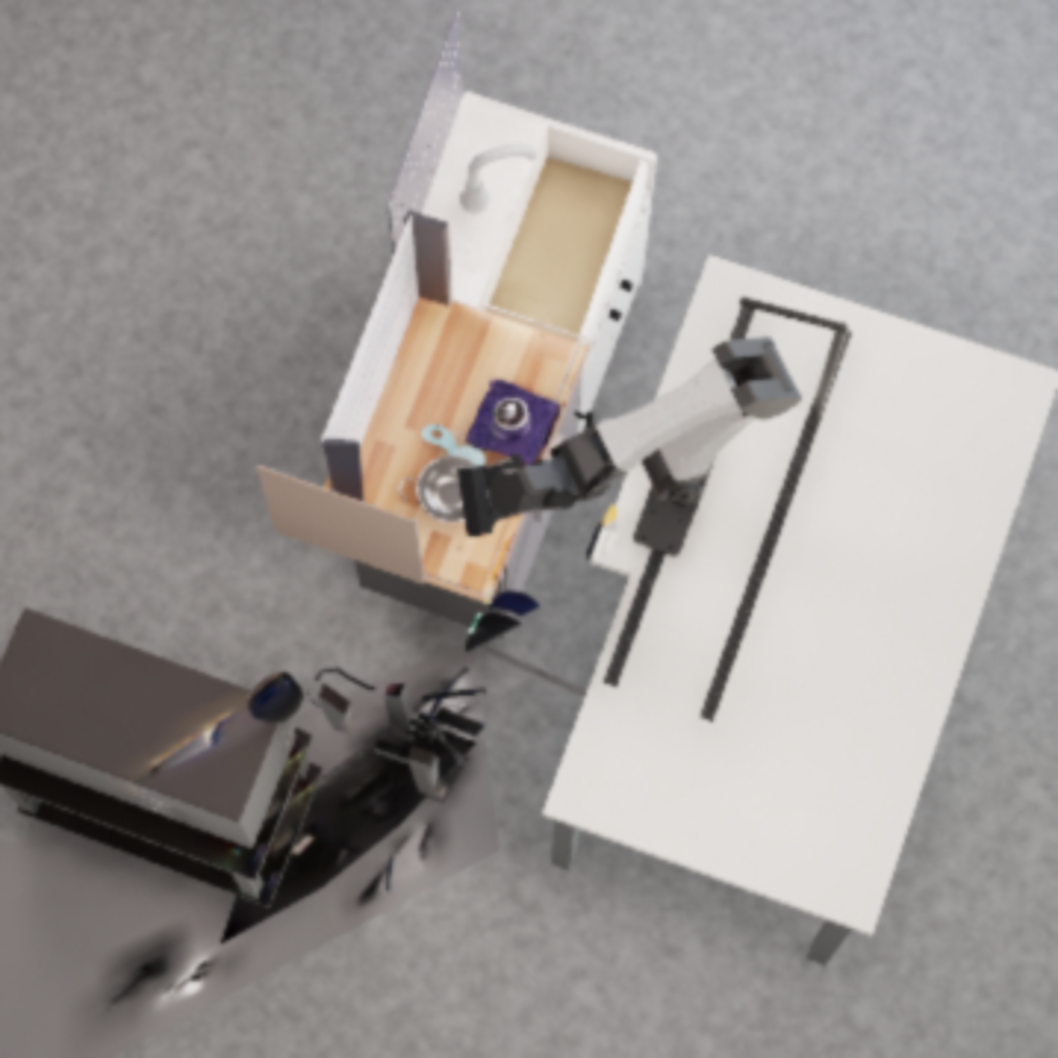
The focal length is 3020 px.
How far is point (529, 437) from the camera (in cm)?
427.4
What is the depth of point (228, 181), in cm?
500.0
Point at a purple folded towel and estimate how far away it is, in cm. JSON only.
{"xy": [523, 443], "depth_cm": 427.3}
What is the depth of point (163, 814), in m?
4.39
